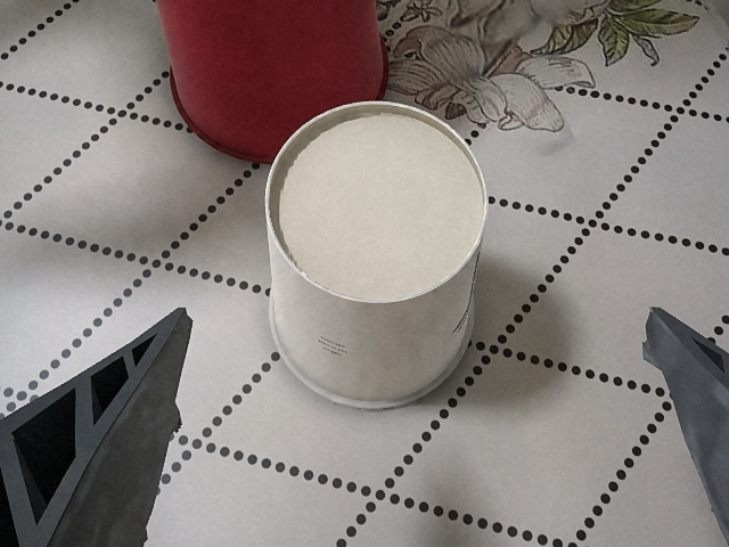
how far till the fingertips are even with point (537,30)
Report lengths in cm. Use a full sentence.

The forward offset of point (537,30) from the gripper's fingertips along the gripper's pointing direction is 19.6 cm.

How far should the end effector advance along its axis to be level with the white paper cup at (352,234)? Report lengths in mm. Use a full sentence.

Along the gripper's pointing direction, the white paper cup at (352,234) lies ahead of the fingertips by 40 mm.

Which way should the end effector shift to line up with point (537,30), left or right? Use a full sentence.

To bring the tool in line with point (537,30), nudge it right.

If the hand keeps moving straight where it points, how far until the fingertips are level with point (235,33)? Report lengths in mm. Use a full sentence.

Only counting the approach direction, point (235,33) is forward of the fingertip plane by 112 mm.

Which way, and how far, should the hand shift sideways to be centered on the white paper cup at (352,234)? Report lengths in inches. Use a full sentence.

With respect to the gripper tips, the lateral displacement of the white paper cup at (352,234) is 0.5 in left.

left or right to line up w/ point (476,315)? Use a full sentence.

Horizontally, point (476,315) is offset from the gripper to the right.

